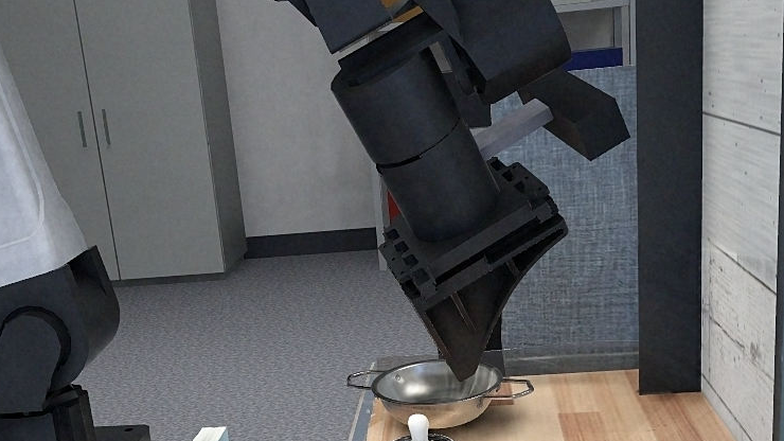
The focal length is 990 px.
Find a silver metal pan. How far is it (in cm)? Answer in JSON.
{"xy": [414, 392], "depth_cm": 77.8}
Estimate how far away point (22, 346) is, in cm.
55.5
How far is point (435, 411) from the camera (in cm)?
69.8
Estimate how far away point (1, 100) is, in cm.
54.5
